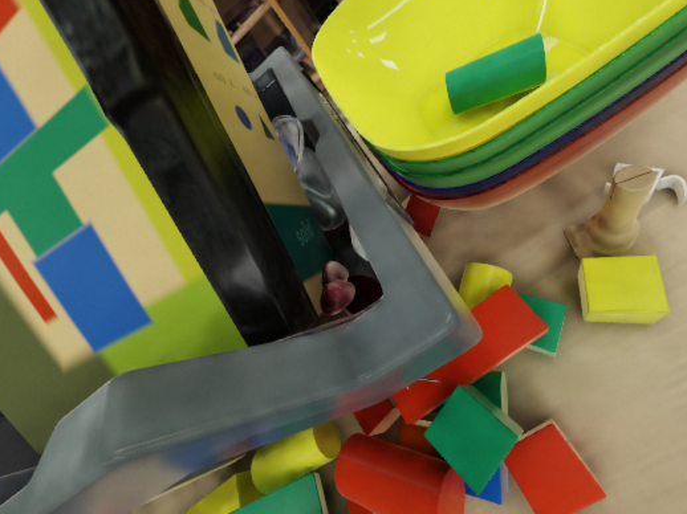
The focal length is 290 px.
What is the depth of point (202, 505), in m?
0.21
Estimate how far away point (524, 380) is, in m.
0.17
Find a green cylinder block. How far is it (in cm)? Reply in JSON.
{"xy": [471, 77], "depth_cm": 19.3}
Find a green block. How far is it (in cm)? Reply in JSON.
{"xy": [467, 447], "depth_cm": 12.4}
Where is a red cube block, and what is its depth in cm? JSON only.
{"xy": [562, 473], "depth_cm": 12.8}
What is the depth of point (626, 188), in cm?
12.5
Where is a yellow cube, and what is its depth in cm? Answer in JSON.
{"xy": [631, 298], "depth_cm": 14.0}
